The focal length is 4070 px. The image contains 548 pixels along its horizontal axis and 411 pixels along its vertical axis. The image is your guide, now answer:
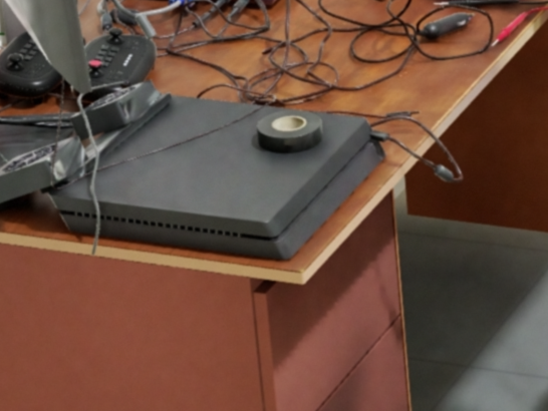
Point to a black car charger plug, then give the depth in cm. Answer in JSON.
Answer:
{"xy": [455, 22], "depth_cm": 485.8}

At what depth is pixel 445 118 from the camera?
465.6cm

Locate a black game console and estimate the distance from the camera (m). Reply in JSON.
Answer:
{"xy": [239, 209], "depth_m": 4.387}

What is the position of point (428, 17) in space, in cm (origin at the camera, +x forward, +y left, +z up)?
(491.5, -18.6, 22.8)

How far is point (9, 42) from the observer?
494.1 centimetres

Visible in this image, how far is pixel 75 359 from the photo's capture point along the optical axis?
4523 mm

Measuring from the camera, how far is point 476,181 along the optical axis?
236.67 inches

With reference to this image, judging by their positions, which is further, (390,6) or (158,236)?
(390,6)

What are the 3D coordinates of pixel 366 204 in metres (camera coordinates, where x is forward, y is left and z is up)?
(4.477, -0.102, 0.001)

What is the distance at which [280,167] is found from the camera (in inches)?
175.97

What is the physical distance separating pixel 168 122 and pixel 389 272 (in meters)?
0.317

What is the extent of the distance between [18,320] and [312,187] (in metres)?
0.371

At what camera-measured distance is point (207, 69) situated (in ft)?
15.853

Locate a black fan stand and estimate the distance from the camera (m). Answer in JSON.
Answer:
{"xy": [125, 116], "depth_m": 4.582}

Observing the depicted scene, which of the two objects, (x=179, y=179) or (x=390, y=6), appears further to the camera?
(x=390, y=6)

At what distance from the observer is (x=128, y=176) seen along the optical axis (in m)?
4.482

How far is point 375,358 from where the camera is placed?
4.676 metres

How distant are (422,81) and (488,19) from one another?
0.186m

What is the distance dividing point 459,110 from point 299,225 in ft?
1.224
